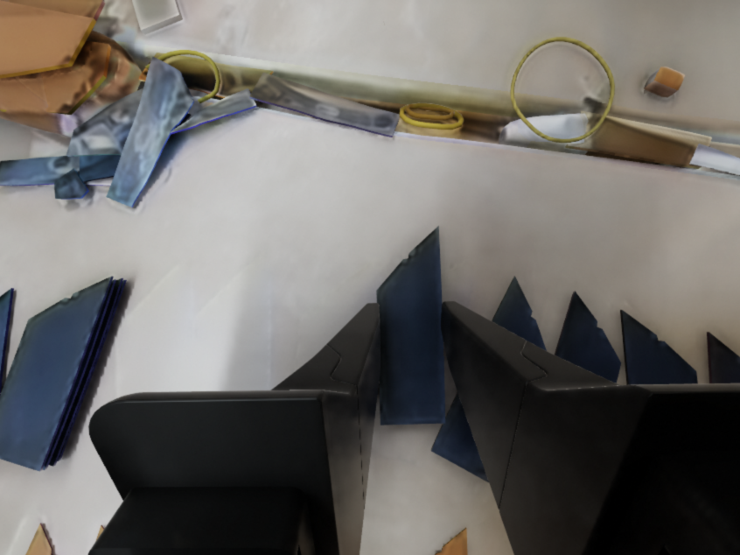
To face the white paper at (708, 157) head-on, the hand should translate 10.8cm to the right and 5.0cm up.
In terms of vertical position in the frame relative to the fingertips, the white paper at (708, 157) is further up.
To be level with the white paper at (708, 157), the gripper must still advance 3.0cm.
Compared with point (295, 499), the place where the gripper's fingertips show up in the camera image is higher.
